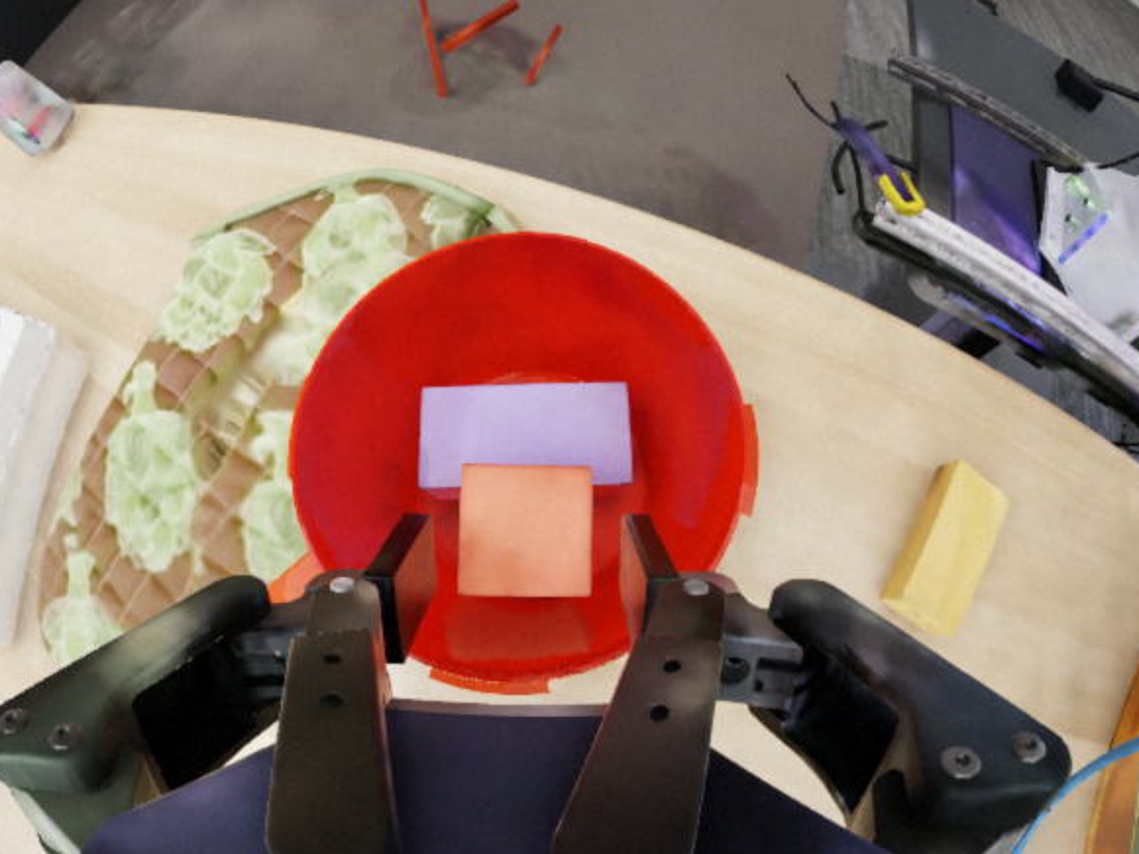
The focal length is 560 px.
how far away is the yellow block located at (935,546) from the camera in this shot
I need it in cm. Maybe 20 cm.
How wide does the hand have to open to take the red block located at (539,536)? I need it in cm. 4 cm or so.
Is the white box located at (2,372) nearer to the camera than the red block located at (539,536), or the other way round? The red block is closest.
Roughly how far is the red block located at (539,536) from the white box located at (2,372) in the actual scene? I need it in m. Looks like 0.30 m.
